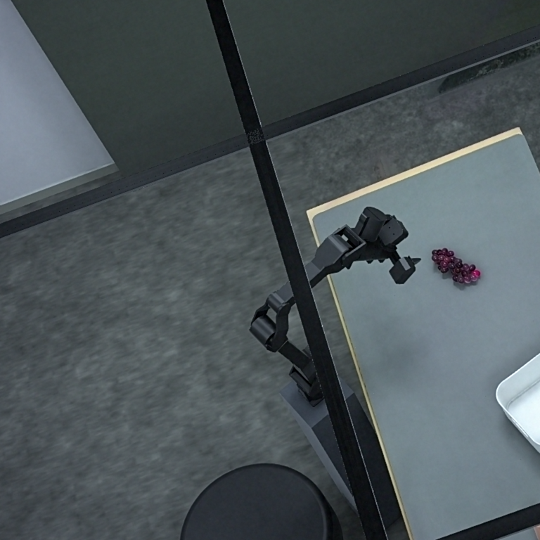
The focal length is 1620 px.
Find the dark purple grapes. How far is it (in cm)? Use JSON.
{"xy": [450, 261], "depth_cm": 414.2}
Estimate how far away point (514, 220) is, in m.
4.197
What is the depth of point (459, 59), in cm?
201.8
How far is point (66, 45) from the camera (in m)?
4.845
